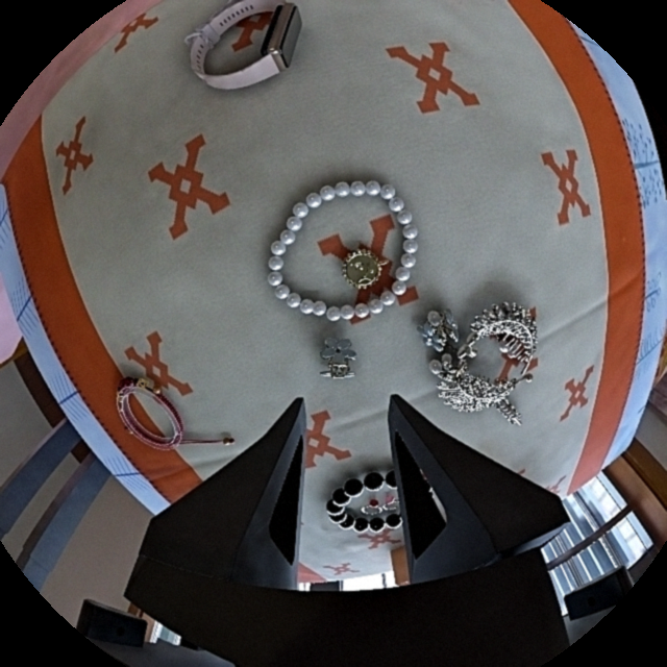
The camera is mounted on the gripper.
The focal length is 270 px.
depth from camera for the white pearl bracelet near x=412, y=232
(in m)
Approximately 0.121 m.
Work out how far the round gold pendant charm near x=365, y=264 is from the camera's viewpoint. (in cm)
Approximately 13.0 cm.
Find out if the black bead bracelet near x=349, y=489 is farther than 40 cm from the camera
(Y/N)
N.
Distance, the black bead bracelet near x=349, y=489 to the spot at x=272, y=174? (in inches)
Approximately 8.3 in.
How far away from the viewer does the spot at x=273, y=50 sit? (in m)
Approximately 0.073 m.
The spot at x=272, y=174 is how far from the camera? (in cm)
Approximately 11.6 cm.
